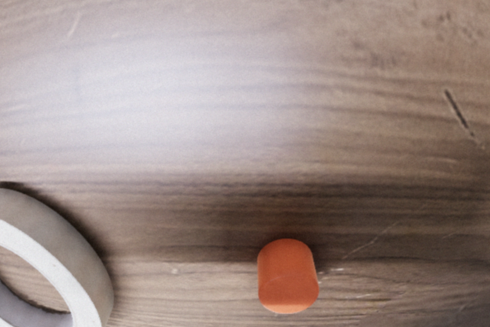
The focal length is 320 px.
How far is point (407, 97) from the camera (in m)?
0.112
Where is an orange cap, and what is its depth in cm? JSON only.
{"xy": [280, 295], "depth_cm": 13.4}
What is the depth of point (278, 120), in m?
0.118
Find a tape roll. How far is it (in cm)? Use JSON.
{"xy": [68, 255], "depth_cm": 13.2}
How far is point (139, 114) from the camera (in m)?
0.116
